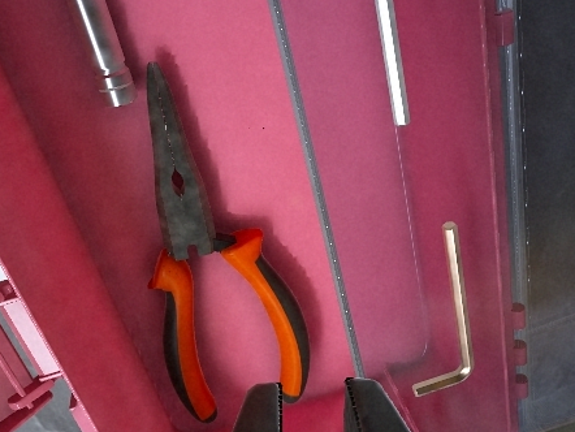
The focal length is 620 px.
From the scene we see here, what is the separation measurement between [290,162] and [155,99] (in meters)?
0.061

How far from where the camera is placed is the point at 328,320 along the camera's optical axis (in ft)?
0.968

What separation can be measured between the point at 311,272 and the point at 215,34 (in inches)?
4.40

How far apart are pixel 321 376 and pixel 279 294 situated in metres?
0.071

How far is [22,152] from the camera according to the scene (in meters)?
0.211

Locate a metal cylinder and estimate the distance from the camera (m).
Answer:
(103, 44), 0.209 m

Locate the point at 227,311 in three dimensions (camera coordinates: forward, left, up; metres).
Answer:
(0.281, 0.027, -0.043)

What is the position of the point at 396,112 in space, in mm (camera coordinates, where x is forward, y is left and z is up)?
(173, -30, 28)

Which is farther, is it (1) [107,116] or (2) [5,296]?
(1) [107,116]

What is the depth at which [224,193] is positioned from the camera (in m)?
0.255

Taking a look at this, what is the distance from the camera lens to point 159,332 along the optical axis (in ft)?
0.914

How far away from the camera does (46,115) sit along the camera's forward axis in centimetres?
22.7

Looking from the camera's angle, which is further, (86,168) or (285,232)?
(285,232)

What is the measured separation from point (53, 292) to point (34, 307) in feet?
0.061

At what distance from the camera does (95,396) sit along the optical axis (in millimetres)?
213

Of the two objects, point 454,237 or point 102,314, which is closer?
point 454,237

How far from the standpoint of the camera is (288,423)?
11.91 inches

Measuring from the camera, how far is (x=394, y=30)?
0.162m
